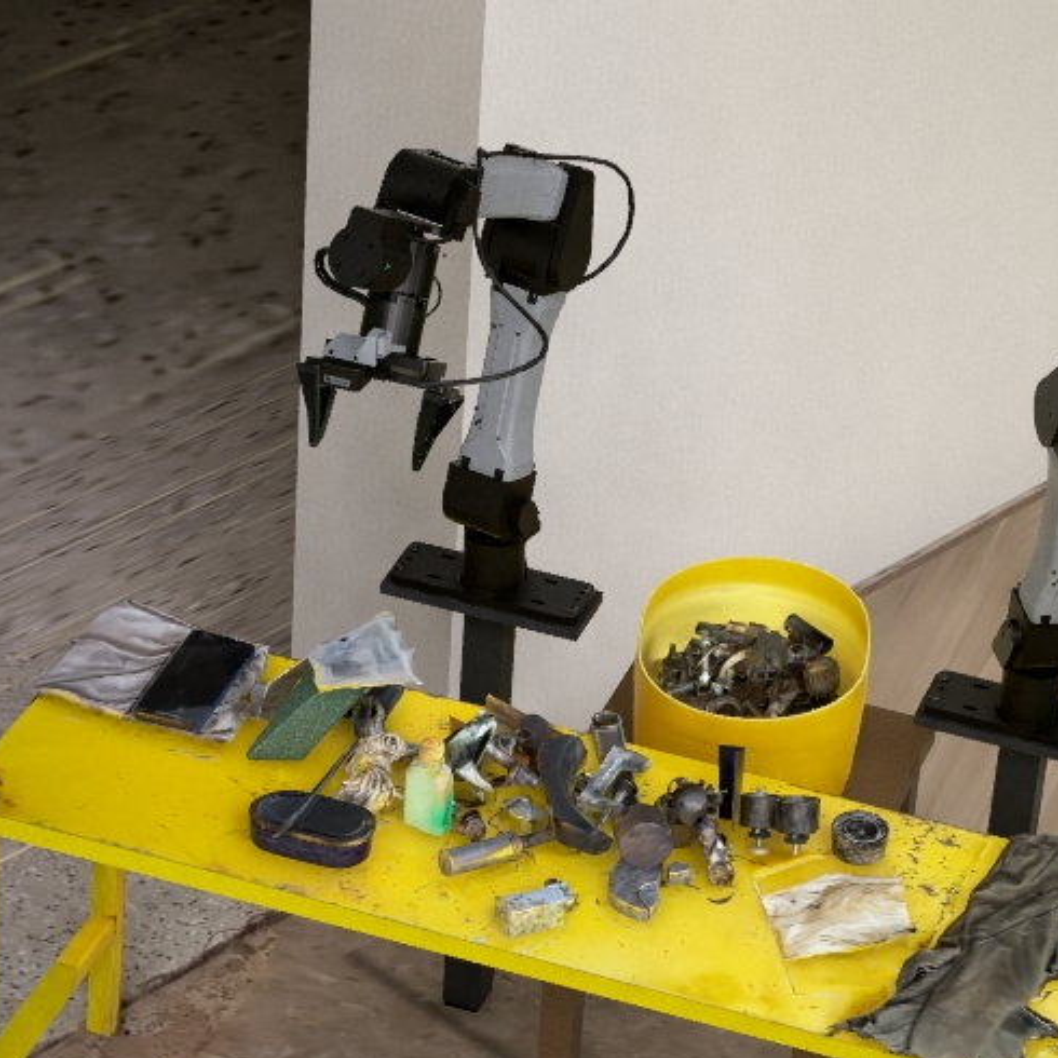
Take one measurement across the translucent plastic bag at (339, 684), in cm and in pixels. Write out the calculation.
Actual size ≈ 16.5 cm
Opposite edges: (257, 737), (403, 643)
Size in the image = √((403 − 257)² + (737 − 643)²) = 174 px
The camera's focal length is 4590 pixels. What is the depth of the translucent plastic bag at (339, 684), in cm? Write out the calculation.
Distance = focal length × actual size ÷ size in the image = 4590 × 16.5 ÷ 174 = 435.3 cm
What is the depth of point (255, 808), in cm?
422.6
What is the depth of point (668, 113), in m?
4.915
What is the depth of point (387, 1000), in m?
4.897
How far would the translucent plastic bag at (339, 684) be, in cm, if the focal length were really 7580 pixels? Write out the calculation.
Distance = focal length × actual size ÷ size in the image = 7580 × 16.5 ÷ 174 = 718.8 cm
